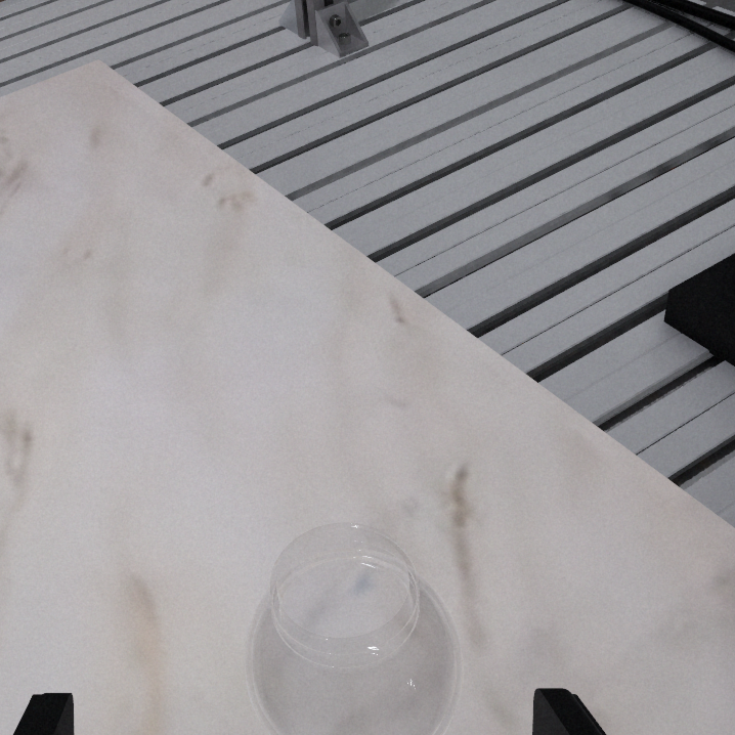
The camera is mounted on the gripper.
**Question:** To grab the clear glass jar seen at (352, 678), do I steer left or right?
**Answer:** Right.

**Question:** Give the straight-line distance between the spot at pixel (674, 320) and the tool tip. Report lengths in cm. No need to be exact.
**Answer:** 39 centimetres.

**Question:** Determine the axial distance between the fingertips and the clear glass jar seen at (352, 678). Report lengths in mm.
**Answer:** 115 millimetres.

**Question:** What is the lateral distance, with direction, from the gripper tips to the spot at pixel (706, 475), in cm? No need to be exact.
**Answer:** Right: 19 centimetres.

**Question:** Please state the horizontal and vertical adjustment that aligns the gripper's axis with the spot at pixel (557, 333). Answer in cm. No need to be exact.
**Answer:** Right: 15 centimetres / up: 5 centimetres.

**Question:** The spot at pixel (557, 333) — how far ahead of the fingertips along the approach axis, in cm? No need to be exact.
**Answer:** 33 centimetres.

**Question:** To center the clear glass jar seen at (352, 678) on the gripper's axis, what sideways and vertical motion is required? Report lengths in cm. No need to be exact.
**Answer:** Right: 2 centimetres / down: 4 centimetres.

